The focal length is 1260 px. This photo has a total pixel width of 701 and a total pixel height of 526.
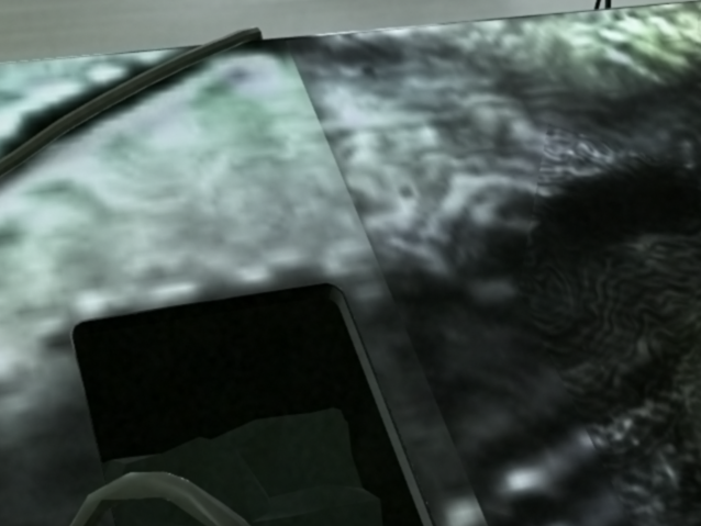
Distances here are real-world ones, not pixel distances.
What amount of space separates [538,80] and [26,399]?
37.7 cm

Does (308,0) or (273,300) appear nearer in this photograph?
(273,300)

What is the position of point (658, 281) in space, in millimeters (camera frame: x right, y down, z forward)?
(168, 10, 695)

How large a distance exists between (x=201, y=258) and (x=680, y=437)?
25.6 cm

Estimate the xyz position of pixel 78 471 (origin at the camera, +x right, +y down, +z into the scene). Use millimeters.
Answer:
(-122, 93, 559)

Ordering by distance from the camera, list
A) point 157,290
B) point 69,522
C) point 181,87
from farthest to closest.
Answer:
1. point 181,87
2. point 157,290
3. point 69,522

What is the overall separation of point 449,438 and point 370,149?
7.39 inches

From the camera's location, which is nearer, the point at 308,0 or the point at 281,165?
the point at 281,165

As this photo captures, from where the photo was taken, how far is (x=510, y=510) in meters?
0.590

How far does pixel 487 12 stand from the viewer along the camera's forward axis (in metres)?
2.178

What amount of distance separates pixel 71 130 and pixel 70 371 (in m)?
0.157

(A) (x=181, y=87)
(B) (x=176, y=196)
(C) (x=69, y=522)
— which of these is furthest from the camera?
(A) (x=181, y=87)

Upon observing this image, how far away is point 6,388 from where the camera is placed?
0.578 m

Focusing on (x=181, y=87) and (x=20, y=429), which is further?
(x=181, y=87)

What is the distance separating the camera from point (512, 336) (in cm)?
65.3

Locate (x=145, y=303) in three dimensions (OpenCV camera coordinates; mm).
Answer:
(-102, 20, 622)

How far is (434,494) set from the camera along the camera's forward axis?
1.925 ft

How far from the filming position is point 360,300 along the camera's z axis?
649 millimetres

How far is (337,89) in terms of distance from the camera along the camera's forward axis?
0.742 metres

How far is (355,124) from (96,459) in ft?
0.859

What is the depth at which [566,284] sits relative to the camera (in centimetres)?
68.1

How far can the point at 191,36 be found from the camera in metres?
2.006

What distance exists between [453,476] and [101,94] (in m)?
0.279
